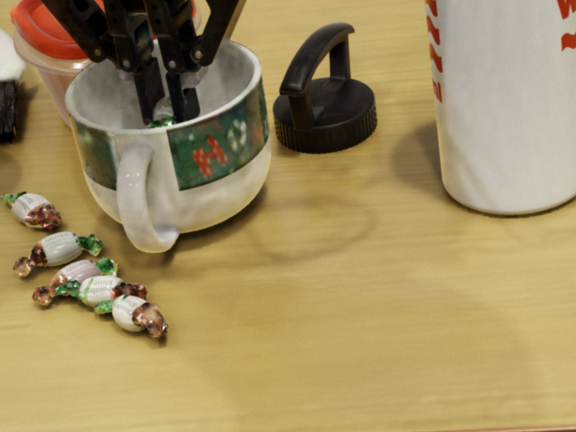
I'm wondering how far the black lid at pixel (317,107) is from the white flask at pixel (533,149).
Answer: ~180mm
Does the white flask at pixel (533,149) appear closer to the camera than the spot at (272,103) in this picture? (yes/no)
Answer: yes
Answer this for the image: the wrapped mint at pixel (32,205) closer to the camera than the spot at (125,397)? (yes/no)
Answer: no
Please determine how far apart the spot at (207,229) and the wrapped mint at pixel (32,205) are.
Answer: ~114mm
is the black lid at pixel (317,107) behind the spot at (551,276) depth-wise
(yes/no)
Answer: yes
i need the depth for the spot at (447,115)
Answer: ~996mm
